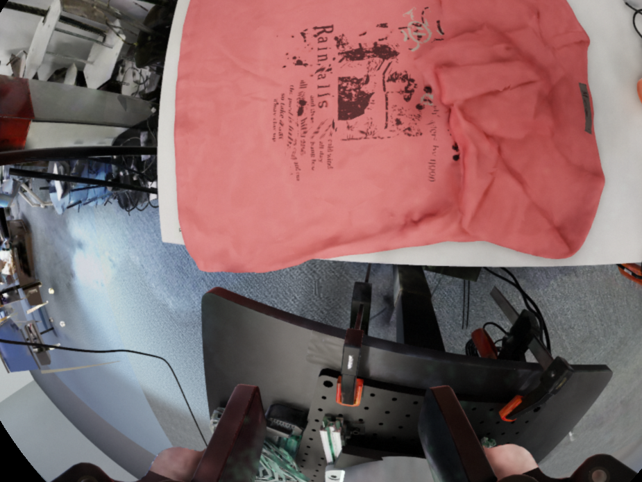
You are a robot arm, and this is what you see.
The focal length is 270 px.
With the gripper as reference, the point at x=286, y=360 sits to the left.
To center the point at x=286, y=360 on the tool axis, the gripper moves 2.4 inches left and 5.1 inches down.
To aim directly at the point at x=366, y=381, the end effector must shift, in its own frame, down.
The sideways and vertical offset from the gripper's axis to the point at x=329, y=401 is 0.5 inches left and 6.9 inches down.
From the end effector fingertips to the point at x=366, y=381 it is 8.9 inches.
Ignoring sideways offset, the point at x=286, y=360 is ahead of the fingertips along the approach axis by 7.7 inches.
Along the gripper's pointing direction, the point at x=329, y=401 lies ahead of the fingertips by 6.9 inches.
